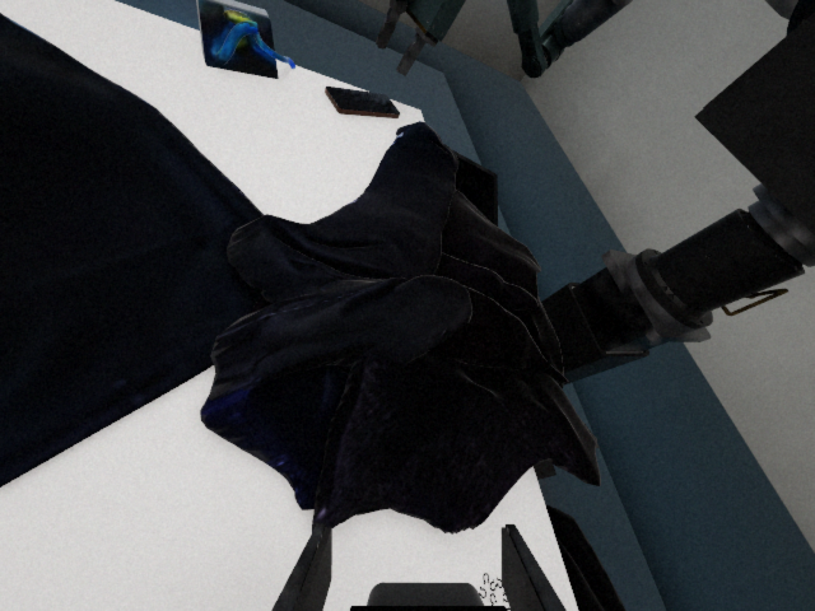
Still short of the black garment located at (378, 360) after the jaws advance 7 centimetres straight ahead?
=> yep
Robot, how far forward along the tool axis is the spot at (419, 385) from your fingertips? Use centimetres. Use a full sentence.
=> In the gripper's forward direction, the gap from the tips to the spot at (419, 385) measures 16 centimetres.
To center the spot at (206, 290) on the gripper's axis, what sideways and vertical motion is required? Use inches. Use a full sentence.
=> Aligning the claw with the spot at (206, 290) in the gripper's frame takes 9 inches to the left and 5 inches up.
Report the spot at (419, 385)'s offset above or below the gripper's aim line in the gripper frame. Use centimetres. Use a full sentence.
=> For the arm to point straight at the spot at (419, 385), its up/down shift in the tool frame is 3 centimetres up.
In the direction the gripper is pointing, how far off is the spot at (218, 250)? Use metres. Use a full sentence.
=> The axial distance from the jaws to the spot at (218, 250) is 0.22 metres.
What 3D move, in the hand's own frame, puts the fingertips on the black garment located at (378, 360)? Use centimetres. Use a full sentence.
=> Using the gripper's own axes, the move from the fingertips to the black garment located at (378, 360) is 3 centimetres to the left, 6 centimetres up and 15 centimetres forward.
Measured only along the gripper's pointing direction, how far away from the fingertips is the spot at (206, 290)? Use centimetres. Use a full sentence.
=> In the pointing direction, the distance still to close between the jaws and the spot at (206, 290) is 20 centimetres.
